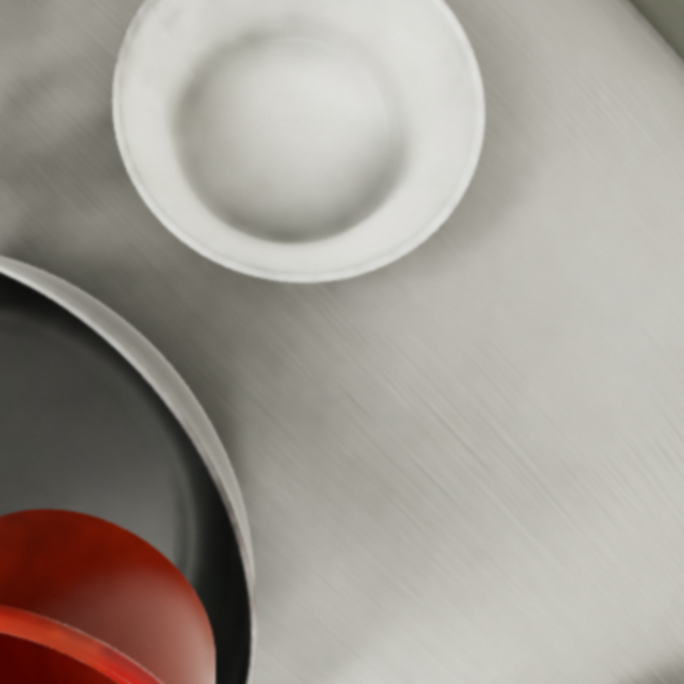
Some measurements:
Is the spot at (117, 372) set back farther from the camera than the spot at (82, 304)?
Yes
Is the spot at (578, 262) set back farther from the camera than the spot at (25, 657)?
Yes
Find the distance between the small white bowl located at (256, 37) and the camera. Use cm. No need to be exact. Say it as you would aloud.
Twenty-eight centimetres
If you measured straight from the spot at (578, 262) to the small white bowl located at (256, 37) with a ruler, what would you get, in cm? No need to be exact. Say it as you would aloud.
Eighteen centimetres
For this image, determine the depth of the spot at (71, 421). Use cm. No need to be exact. Say it as you would aloud.
Twenty-eight centimetres
